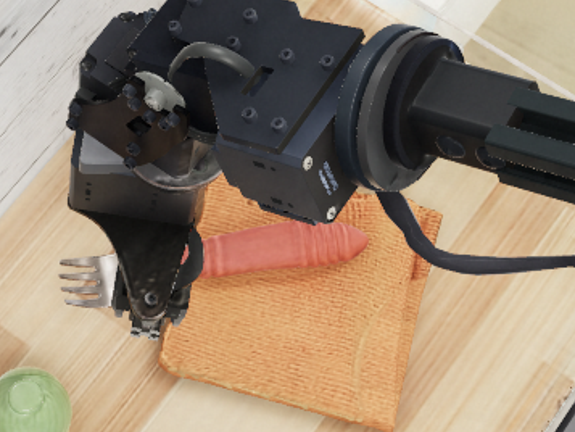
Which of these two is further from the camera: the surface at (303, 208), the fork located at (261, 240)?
From the camera's viewpoint, the farther of the surface at (303, 208) and the fork located at (261, 240) is the fork located at (261, 240).
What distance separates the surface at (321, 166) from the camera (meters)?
From the lens, the surface at (321, 166) is about 0.514 m away.
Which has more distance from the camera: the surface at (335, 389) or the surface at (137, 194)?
Checking the surface at (137, 194) against the surface at (335, 389), the farther from the camera turns out to be the surface at (335, 389).
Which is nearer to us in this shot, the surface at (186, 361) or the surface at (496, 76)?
Depth-wise, of the surface at (186, 361) and the surface at (496, 76), the nearer is the surface at (496, 76).
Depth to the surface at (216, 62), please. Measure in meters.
The surface at (216, 62) lies at roughly 0.537 m from the camera.
